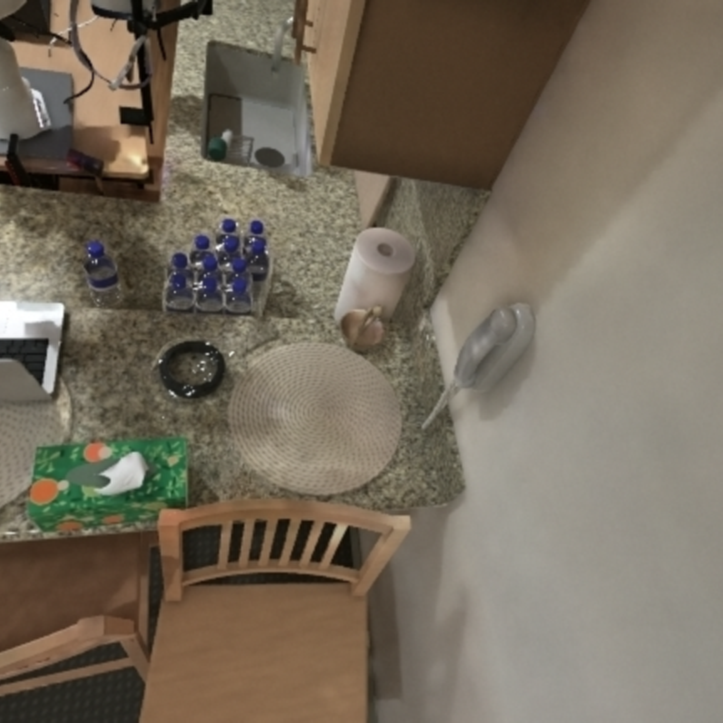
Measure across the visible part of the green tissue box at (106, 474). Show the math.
Actual size ≈ 14.8 cm
Edges: (104, 442), (110, 525)
Size in the image = √((110 − 104)² + (525 − 442)²) = 83 px
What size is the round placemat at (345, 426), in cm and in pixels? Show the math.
Actual size ≈ 30.5 cm
Edges: (264, 406), (399, 440)
Size in the image = √((399 − 264)² + (440 − 406)²) = 139 px
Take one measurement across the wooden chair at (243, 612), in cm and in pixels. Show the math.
Actual size ≈ 45.6 cm
Edges: (160, 605), (367, 624)
Size in the image = √((367 − 160)² + (624 − 605)²) = 208 px
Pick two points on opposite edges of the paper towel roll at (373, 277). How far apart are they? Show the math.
Actual size ≈ 15.0 cm
Edges: (346, 270), (404, 287)
Size in the image = √((404 − 346)² + (287 − 270)²) = 60 px
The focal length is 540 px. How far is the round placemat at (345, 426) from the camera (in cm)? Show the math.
Depth = focal length × actual size / size in the image = 540 × 30.5 / 139 = 118.5 cm
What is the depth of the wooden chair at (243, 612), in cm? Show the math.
Depth = focal length × actual size / size in the image = 540 × 45.6 / 208 = 118.4 cm
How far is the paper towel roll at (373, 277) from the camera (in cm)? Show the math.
Depth = focal length × actual size / size in the image = 540 × 15.0 / 60 = 135.0 cm
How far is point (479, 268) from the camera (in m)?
1.086
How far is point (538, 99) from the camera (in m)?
0.895
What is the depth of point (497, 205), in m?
1.019
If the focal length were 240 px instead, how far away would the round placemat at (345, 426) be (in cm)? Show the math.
Depth = focal length × actual size / size in the image = 240 × 30.5 / 139 = 52.7 cm
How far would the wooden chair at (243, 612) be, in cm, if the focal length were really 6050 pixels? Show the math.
Depth = focal length × actual size / size in the image = 6050 × 45.6 / 208 = 1326.3 cm
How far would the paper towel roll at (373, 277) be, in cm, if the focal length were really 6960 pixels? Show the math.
Depth = focal length × actual size / size in the image = 6960 × 15.0 / 60 = 1740.0 cm
